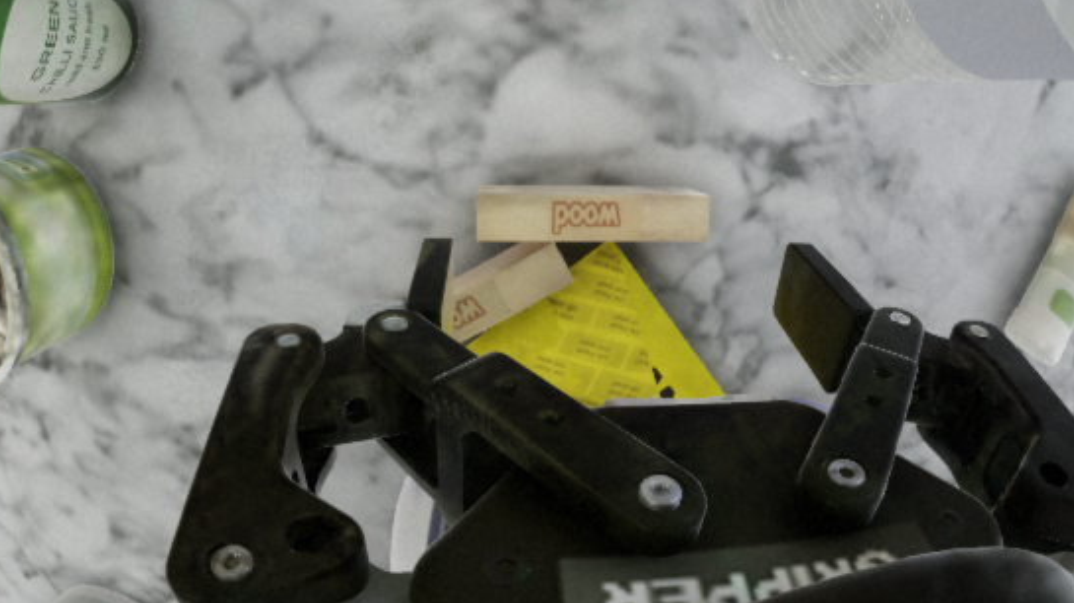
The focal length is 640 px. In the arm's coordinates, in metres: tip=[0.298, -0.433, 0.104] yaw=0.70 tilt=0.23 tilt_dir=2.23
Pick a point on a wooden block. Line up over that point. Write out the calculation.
Wooden block: pixel (690, 221)
Where the gripper would land: (596, 233)
Offset right in the picture ≈ 0.031 m
Offset up in the picture ≈ 0.004 m
Picture right, in the arm's axes = (cos(yaw), sin(yaw)) = (cos(0.70), sin(0.70)) = (0.765, 0.644)
Picture up, in the arm's axes = (-sin(yaw), cos(yaw)) = (-0.644, 0.765)
Move = offset right × picture right + offset up × picture up = 0.031 × (0.765, 0.644) + 0.004 × (-0.644, 0.765) = (0.021, 0.023) m
Goal = tip + move = (0.298, -0.433) + (0.021, 0.023) = (0.319, -0.410) m
Length of the move = √(0.021² + 0.023²) = 0.031 m
Lined up already (within 0.02 m)? 0.031 ≥ 0.02, so no
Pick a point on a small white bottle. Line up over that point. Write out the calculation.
Small white bottle: pixel (1055, 314)
Where the gripper would land: (596, 233)
Offset right in the picture ≈ 0.214 m
Offset up in the picture ≈ -0.033 m
Picture right, in the arm's axes = (cos(yaw), sin(yaw)) = (cos(0.70), sin(0.70)) = (0.765, 0.644)
Picture up, in the arm's axes = (-sin(yaw), cos(yaw)) = (-0.644, 0.765)
Move = offset right × picture right + offset up × picture up = 0.214 × (0.765, 0.644) + (-0.033) × (-0.644, 0.765) = (0.185, 0.113) m
Goal = tip + move = (0.298, -0.433) + (0.185, 0.113) = (0.483, -0.320) m
Length of the move = √(0.185² + 0.113²) = 0.217 m
Lined up already (within 0.02 m)? 0.217 ≥ 0.02, so no
